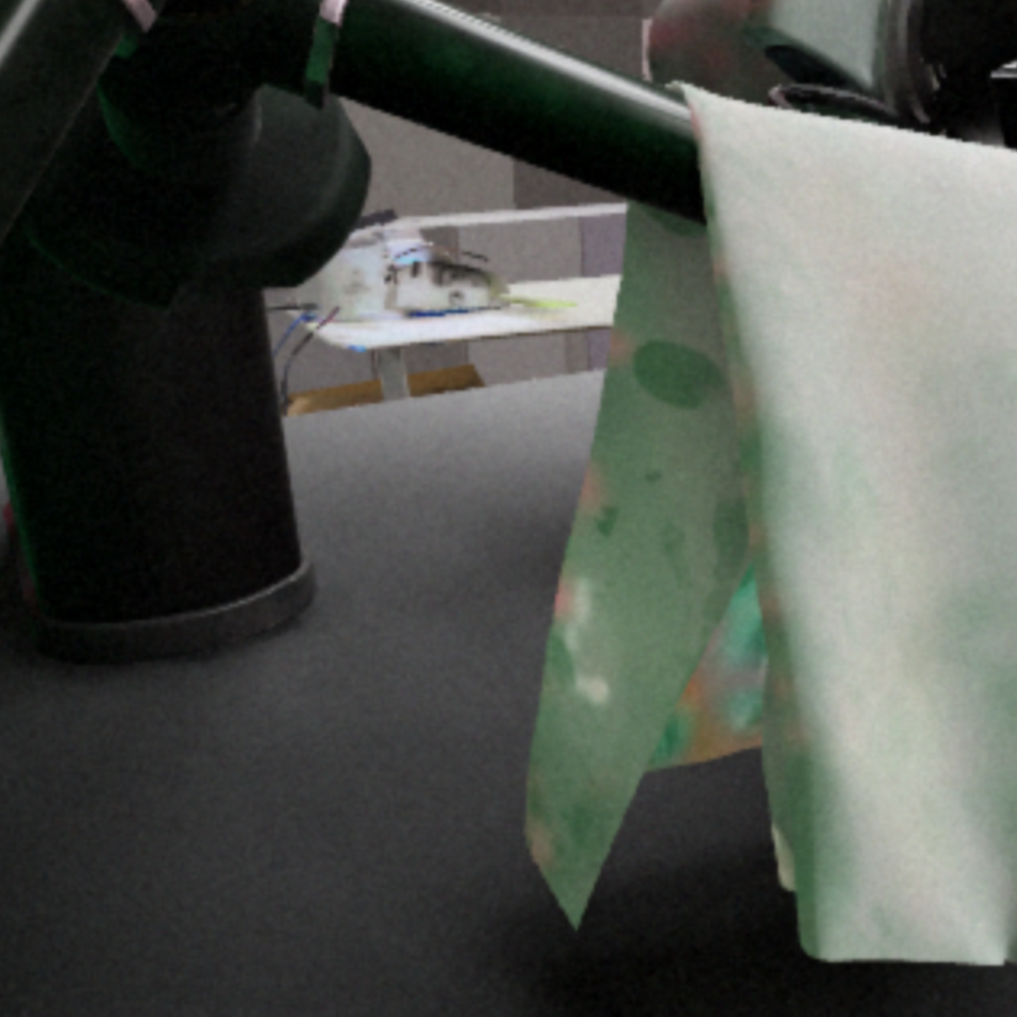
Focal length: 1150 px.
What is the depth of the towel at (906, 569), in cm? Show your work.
Actual size: about 15.0 cm
Endpoints: (835, 961), (985, 145)
Apparent size = sqrt((985 - 835)^2 + (961 - 145)^2) = 830 px
Depth = focal length * actual size / apparent size = 1150 * 15.0 / 830 = 20.8 cm
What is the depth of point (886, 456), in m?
0.21
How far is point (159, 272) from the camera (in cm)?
22.6
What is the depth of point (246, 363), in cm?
43.8
